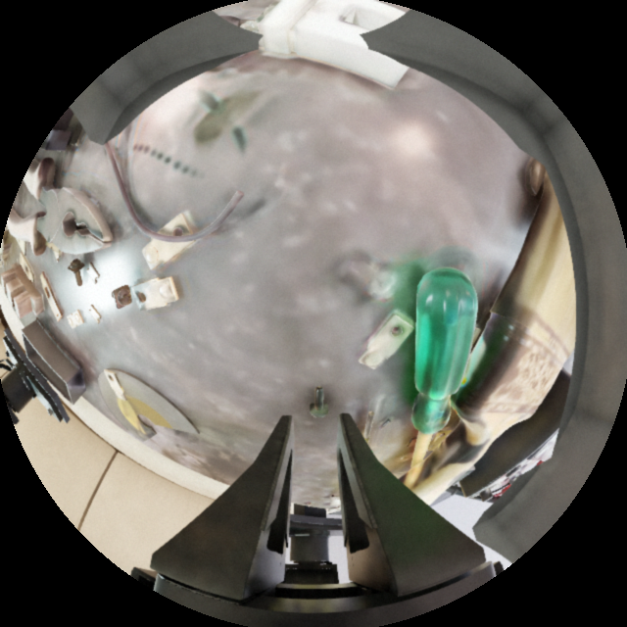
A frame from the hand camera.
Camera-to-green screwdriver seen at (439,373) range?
7 cm
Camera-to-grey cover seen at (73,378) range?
9 cm
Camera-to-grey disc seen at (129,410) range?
12 cm
